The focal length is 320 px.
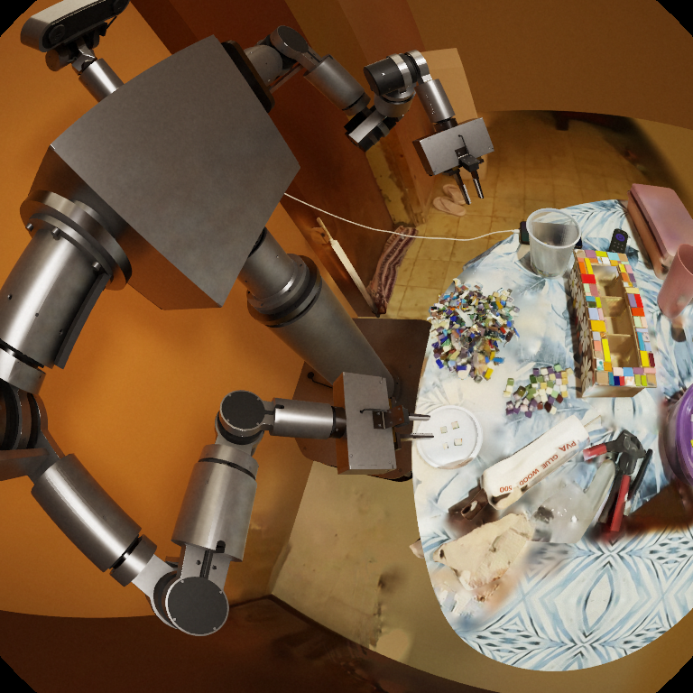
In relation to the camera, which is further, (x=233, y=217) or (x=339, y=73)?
(x=339, y=73)

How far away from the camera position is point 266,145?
1.433 ft

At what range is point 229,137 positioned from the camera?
368 mm

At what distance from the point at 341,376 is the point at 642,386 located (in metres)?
0.49

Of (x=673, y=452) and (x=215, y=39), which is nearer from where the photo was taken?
(x=215, y=39)

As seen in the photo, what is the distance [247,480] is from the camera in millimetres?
346

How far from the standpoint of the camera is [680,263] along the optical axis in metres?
0.33

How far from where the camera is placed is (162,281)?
375mm

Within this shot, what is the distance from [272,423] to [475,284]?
51.9 cm

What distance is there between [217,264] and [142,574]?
40.3cm

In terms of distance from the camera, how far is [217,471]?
329mm

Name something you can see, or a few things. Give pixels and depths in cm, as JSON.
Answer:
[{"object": "translucent plastic tub", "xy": [550, 255], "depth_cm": 52.8}, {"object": "beige rag", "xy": [495, 553], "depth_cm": 40.4}, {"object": "white glue bottle", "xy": [532, 463], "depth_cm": 40.4}, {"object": "clear plastic packaging", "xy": [566, 510], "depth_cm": 38.5}, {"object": "red handled tile nippers", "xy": [628, 449], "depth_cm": 37.3}, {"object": "mosaic wooden box", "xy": [605, 307], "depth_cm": 47.6}]

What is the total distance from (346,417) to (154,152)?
0.42 meters

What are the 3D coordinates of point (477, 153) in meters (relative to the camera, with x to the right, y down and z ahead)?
(0.254, -0.372, 0.506)

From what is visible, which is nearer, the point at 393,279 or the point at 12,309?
the point at 12,309

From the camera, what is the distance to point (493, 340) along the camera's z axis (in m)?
0.58

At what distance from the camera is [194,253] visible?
35.1 cm

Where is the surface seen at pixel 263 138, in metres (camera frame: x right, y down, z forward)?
(-0.133, -0.334, 0.428)
